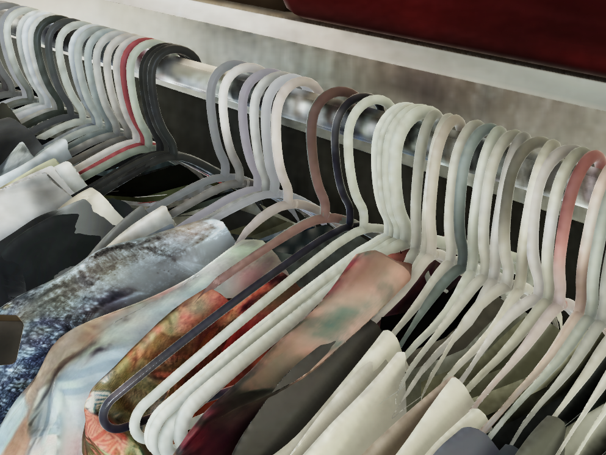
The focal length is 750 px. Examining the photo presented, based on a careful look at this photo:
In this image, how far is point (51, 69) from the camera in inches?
32.45

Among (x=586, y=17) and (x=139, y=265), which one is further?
(x=139, y=265)

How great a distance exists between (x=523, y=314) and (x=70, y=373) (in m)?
0.375

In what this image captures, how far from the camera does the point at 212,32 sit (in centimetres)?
101.6

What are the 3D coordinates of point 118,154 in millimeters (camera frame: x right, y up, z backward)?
(-183, 72, -750)

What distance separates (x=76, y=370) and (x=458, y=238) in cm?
30.1

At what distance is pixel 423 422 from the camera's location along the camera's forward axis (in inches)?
16.80

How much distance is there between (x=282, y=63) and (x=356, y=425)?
1.944 feet

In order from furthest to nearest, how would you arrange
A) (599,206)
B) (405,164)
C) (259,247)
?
(405,164), (259,247), (599,206)

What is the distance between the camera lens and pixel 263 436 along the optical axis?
442mm

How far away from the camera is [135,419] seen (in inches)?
20.46

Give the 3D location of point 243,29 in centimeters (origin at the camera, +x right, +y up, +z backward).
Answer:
(-5.0, 16.9, -64.6)

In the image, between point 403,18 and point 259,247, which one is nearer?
point 403,18

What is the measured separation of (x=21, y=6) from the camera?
0.880 m

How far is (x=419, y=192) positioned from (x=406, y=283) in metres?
0.067

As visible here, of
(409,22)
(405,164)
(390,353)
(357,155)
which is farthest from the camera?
(357,155)

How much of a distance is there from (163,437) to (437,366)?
185mm

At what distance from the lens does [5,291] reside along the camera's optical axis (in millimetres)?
676

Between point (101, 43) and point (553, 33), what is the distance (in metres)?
0.465

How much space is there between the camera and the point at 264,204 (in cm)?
103.5

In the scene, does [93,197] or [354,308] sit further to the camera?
[93,197]

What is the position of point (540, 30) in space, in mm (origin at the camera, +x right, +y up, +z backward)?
(149, 124, -466)

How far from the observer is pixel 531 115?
725 millimetres
